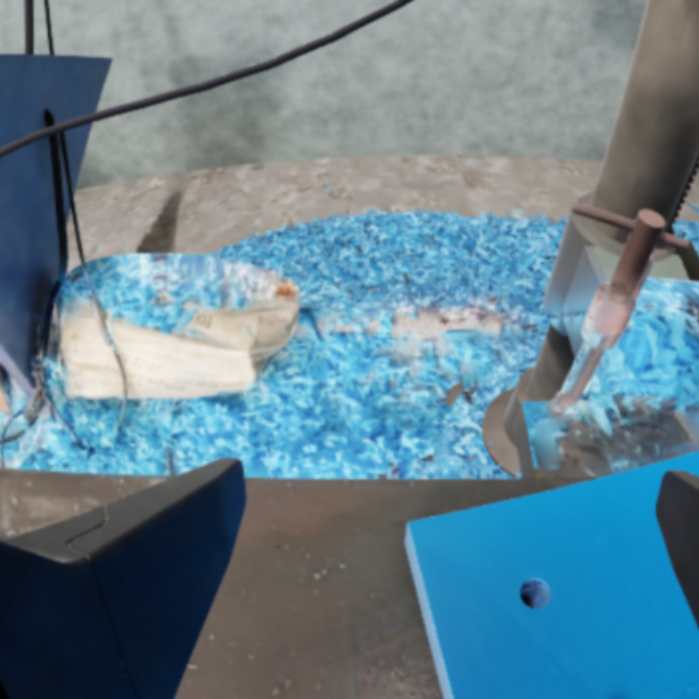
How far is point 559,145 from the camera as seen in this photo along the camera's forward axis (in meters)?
1.515

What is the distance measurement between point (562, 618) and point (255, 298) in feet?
2.592

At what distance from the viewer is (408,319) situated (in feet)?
3.803

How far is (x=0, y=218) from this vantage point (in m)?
0.760

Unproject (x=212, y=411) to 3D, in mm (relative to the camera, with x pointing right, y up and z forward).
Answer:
(-258, -113, 1033)

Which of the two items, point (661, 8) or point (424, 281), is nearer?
point (661, 8)

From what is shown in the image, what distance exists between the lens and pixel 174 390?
102.7cm

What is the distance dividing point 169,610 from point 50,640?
28 millimetres

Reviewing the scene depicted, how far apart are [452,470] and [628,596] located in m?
0.638

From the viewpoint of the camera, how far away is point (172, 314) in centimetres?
97.6

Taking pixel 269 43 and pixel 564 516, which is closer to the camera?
pixel 564 516

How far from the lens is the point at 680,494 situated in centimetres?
9.2

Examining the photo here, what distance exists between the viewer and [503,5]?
46.77 inches

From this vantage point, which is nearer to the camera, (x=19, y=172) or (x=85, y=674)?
(x=85, y=674)

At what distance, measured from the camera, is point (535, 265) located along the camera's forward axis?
1.196m

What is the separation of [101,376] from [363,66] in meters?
0.975

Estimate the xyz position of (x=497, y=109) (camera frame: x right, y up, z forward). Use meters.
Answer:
(0.394, 0.672, 1.428)
